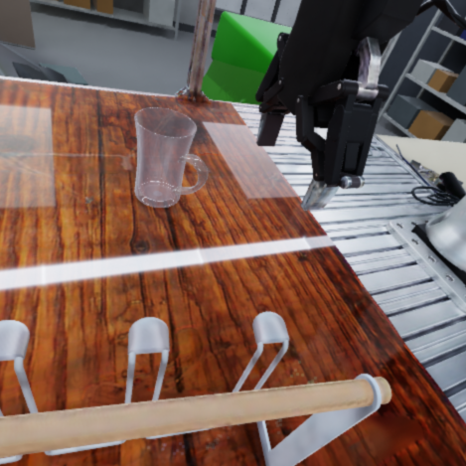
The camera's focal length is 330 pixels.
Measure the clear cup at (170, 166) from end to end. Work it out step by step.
True size ≈ 14.4 cm
Endpoints: (170, 109), (171, 205)
Size in pixels = √((171 − 170)² + (205 − 109)²) = 96 px
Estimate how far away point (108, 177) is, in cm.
54.5
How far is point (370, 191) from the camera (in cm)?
77.6
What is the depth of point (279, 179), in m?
0.695
